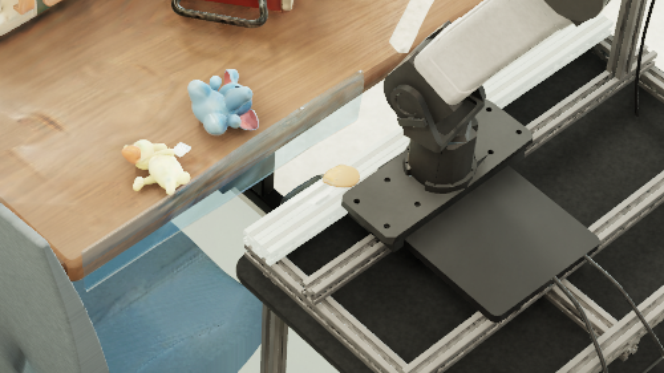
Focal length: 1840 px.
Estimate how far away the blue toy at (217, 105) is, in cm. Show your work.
Real size ≈ 6.2 cm
Edges: (192, 111), (252, 97)
Size in pixels = √((252 − 192)² + (111 − 97)²) = 62 px
Depth = focal length × real size ÷ size in pixels = 1840 × 6.2 ÷ 62 = 184.0 cm
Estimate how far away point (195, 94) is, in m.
1.78
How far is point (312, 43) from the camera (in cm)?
190.7
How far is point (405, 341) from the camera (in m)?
1.68
